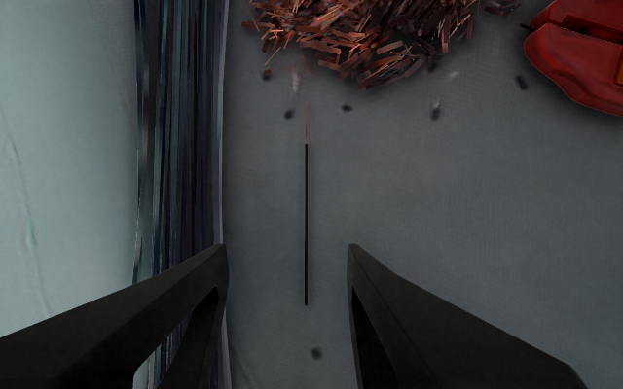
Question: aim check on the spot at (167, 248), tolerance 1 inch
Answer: No.

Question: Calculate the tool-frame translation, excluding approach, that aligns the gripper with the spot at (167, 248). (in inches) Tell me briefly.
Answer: Move the gripper 2.1 inches left and 0.7 inches down.

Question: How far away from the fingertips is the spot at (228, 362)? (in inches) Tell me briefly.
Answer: 2.9 inches.

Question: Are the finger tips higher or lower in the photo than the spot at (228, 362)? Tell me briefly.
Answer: The finger tips are higher in the photo.

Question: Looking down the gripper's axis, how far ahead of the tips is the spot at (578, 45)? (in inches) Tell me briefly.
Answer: The spot at (578, 45): 2.1 inches.

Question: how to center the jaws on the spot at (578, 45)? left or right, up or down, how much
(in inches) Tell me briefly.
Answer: Slide 4.4 inches right and 2.4 inches up.

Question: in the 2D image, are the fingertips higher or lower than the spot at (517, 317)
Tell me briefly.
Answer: The fingertips are higher in the 2D image.

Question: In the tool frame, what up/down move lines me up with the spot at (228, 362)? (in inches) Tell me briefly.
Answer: It's 2.6 inches down.

